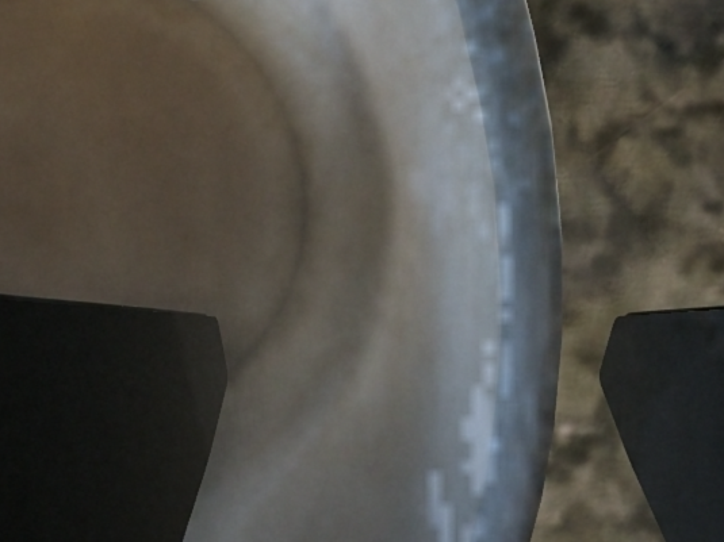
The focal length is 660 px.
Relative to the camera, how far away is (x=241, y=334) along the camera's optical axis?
0.389 feet

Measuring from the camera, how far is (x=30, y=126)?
4.41 inches

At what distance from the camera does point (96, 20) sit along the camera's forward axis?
108mm

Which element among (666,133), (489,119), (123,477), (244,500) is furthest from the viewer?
(666,133)

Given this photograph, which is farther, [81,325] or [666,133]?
[666,133]

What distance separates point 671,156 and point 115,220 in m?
0.10

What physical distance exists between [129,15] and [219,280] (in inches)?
1.83

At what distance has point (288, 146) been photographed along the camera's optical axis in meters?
0.11

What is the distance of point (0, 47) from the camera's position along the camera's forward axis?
4.30 inches

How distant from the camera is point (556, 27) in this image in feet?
0.41

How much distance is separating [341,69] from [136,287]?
0.05 metres

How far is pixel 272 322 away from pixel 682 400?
7.1 cm

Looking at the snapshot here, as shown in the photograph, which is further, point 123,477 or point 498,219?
point 123,477

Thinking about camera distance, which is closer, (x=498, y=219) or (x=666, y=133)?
(x=498, y=219)

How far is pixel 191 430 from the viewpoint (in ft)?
0.24

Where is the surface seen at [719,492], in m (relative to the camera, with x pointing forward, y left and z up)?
(0.061, -0.033, -0.021)

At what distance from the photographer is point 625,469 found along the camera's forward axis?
0.12 m

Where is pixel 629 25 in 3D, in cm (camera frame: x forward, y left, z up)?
(12.4, -5.1, 4.7)

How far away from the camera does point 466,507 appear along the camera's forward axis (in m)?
0.04

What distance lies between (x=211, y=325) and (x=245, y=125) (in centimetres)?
4.3

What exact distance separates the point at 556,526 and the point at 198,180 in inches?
3.67

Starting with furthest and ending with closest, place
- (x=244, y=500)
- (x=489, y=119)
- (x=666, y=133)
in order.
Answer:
(x=666, y=133)
(x=244, y=500)
(x=489, y=119)

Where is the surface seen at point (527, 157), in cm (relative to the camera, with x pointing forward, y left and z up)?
(3.2, -0.8, 0.6)
